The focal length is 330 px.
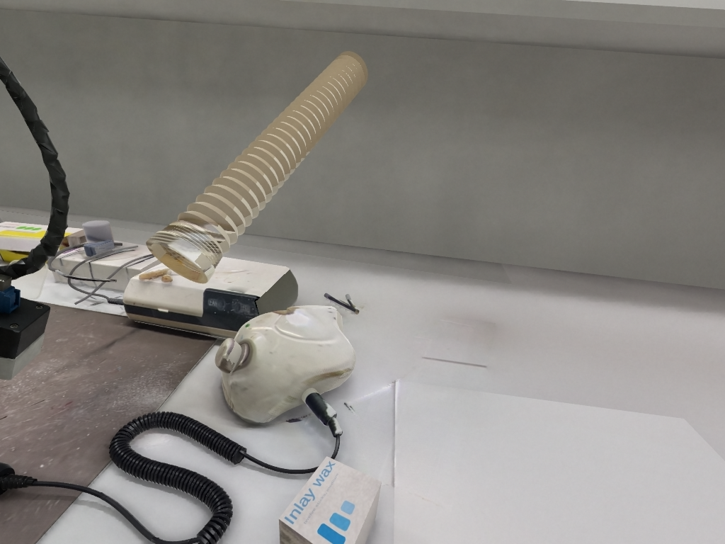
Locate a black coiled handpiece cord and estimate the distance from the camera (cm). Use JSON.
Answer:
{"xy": [219, 513], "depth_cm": 25.1}

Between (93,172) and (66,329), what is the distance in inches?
23.30

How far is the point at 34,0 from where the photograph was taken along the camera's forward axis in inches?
24.41

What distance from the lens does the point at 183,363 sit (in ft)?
1.343

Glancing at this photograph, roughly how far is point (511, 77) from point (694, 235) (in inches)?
21.63

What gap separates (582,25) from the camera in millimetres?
495

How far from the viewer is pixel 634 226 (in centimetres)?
74.3

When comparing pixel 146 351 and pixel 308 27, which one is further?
pixel 308 27

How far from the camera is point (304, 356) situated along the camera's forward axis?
35.6 centimetres

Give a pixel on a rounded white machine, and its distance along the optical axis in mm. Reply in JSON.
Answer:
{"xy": [280, 377], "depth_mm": 341}

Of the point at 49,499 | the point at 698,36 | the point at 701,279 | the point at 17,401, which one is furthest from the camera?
the point at 701,279

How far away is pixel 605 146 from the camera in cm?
68.6

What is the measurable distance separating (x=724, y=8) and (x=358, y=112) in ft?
3.085

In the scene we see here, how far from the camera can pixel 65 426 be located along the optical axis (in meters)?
0.319

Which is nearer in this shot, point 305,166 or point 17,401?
point 17,401

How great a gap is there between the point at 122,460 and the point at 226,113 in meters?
0.707

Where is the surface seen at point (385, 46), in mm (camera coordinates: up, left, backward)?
(453, -46, -659)

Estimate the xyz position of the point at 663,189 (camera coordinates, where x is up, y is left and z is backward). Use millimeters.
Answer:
(178, -649, -706)

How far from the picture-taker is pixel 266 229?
852 millimetres
